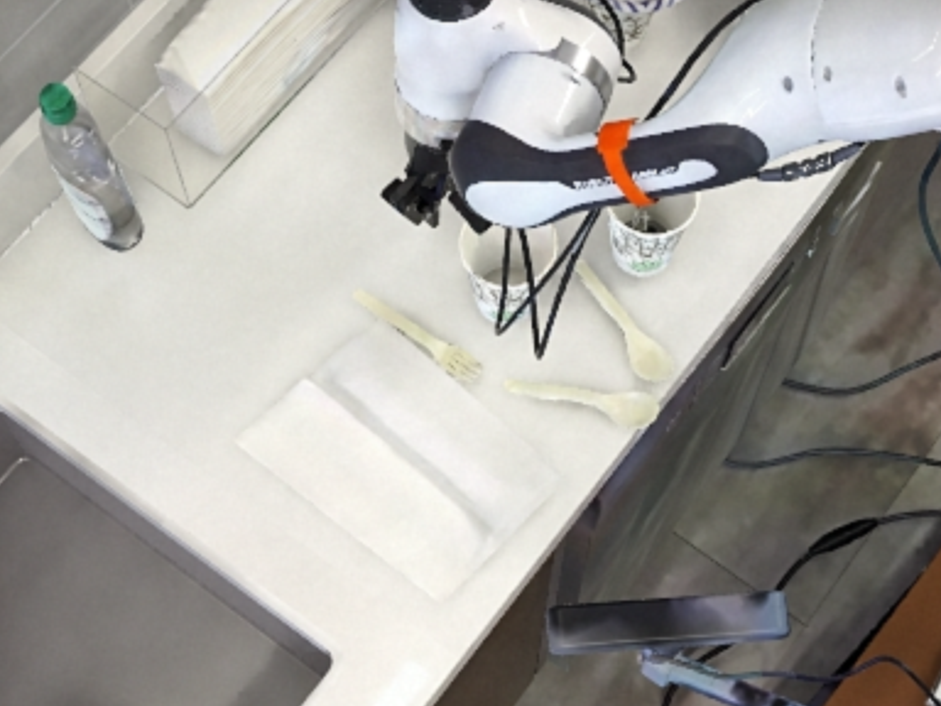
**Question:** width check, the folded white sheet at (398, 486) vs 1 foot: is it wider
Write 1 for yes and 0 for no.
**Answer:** 0

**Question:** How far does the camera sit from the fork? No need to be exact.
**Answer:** It's about 6 feet away.

